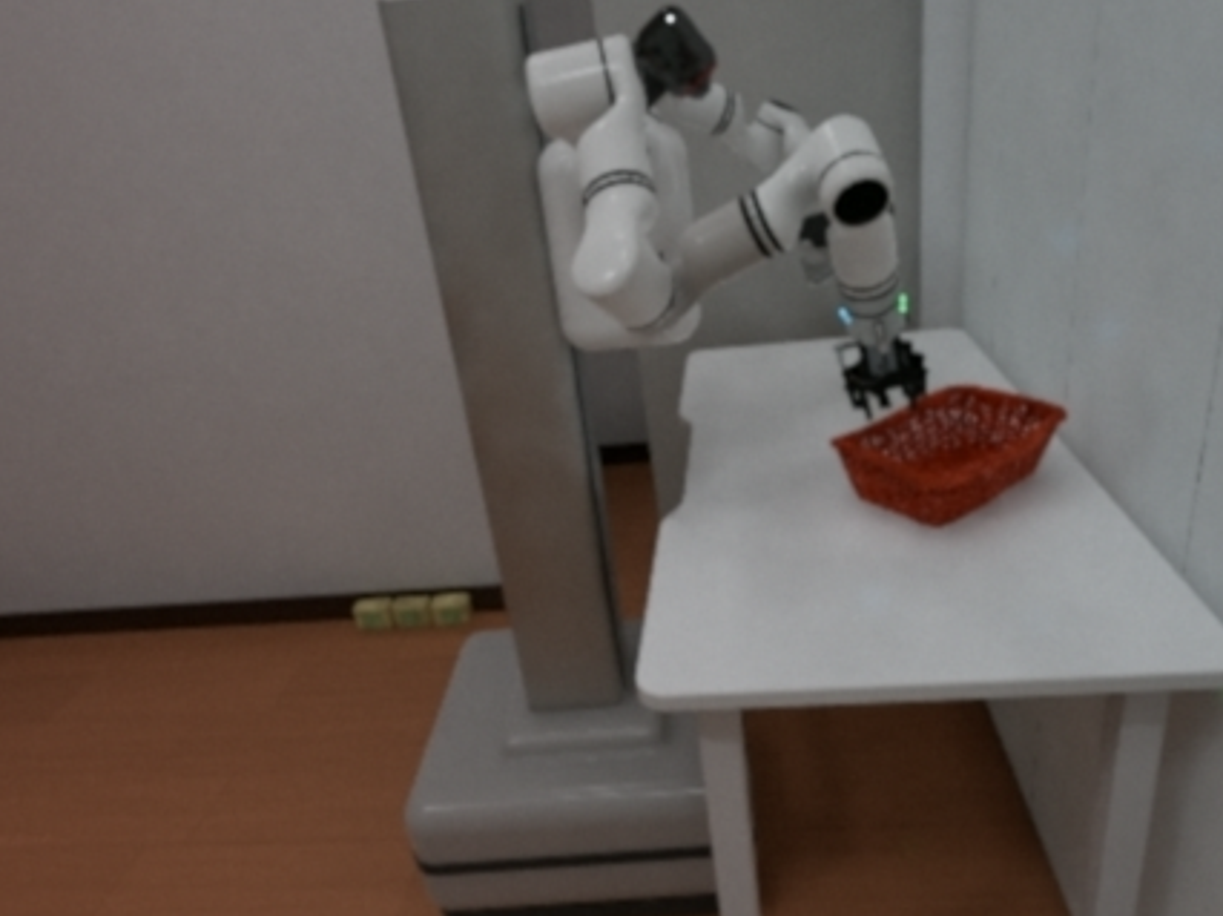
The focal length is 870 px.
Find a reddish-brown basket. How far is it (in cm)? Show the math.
Position in the image: (908, 492)
Endpoints: (857, 496), (1056, 405)
Size in the image = sqrt((1056 - 857)**2 + (496 - 405)**2) = 219 px
Physical size ~ 29.3 cm
Depth = focal length * physical size / size in the image = 870 * 29.3 / 219 = 116.4 cm
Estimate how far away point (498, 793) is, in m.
1.34
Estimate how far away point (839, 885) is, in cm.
148.8
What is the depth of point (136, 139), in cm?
194.3
